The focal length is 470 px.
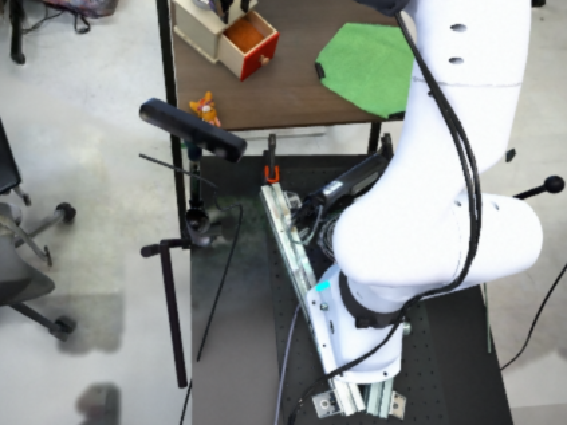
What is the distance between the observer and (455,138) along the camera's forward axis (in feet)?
1.498

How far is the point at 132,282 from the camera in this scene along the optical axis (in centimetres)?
164.1

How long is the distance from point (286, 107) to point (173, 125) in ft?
1.570

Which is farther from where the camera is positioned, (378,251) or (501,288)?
(501,288)

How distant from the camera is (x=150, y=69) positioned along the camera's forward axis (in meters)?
1.994

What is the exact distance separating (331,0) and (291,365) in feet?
3.193

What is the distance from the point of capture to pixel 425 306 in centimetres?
98.5

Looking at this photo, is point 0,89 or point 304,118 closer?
point 304,118

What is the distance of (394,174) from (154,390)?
1279mm

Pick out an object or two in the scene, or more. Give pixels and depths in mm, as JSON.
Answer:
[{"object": "wooden box", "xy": [213, 47], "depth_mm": 1127}, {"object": "orange plush toy", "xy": [208, 117], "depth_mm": 1088}]

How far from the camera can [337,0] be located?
131.5 cm

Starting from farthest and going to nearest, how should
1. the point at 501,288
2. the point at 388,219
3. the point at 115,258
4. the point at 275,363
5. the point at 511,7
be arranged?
the point at 501,288, the point at 115,258, the point at 275,363, the point at 388,219, the point at 511,7

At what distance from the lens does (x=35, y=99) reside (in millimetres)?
1861

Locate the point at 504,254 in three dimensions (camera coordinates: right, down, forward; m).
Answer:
(0.253, 0.048, 0.561)

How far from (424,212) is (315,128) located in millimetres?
1515

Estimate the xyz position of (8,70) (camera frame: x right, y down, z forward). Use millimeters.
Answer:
(-1141, -590, 1895)

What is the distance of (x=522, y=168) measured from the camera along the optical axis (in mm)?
2059

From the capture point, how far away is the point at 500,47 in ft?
1.511
